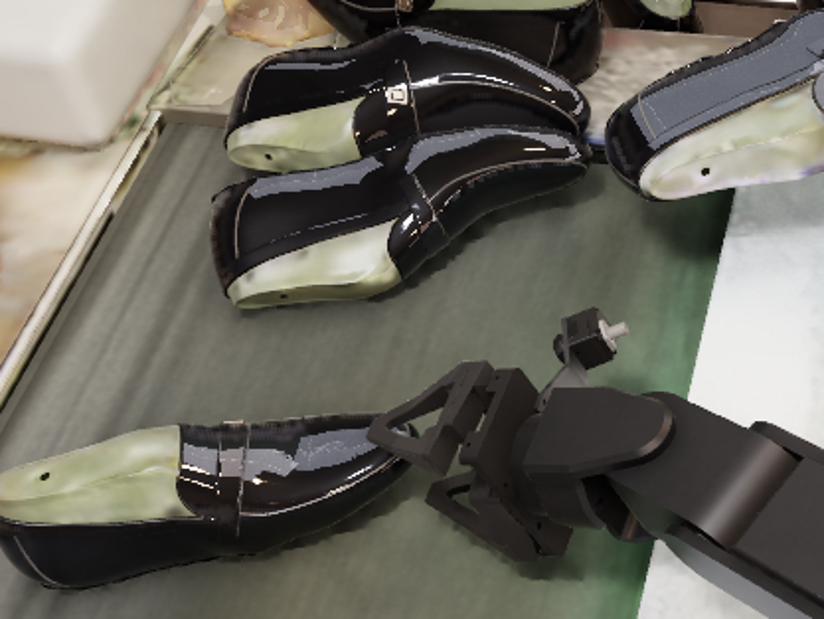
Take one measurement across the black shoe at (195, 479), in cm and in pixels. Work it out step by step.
Physical span ≈ 8.9 cm
Opposite edges: (184, 423), (212, 559)
Apparent span = √((212 − 184)² + (559 − 423)²) = 139 px
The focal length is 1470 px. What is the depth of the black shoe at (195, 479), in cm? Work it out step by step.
Distance = focal length × physical span ÷ apparent span = 1470 × 8.9 ÷ 139 = 94.1 cm
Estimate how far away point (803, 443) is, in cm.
72.0
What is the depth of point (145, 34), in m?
1.184
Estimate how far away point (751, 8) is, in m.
1.289
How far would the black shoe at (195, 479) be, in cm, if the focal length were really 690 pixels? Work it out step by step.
Distance = focal length × physical span ÷ apparent span = 690 × 8.9 ÷ 139 = 44.2 cm
